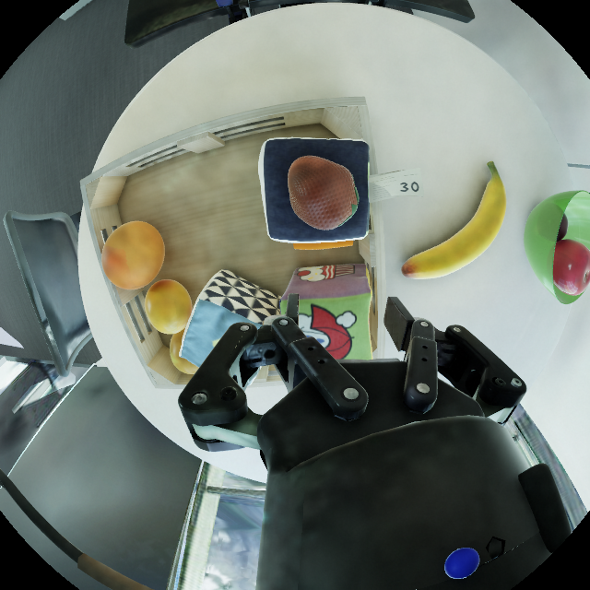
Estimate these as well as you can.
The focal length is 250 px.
Prompt: Of the yellow banana at column 442, row 254 and the strawberry at column 324, row 196, which one is farther from the camera?
Response: The yellow banana

Prompt: Which of the two, the yellow orange fruit at column 171, row 296 or the surface at column 100, row 303, is further from the camera?
Response: The surface at column 100, row 303

Prompt: Hey, which is nearer the camera, the surface at column 193, row 358 or the surface at column 74, row 283?
Response: The surface at column 193, row 358

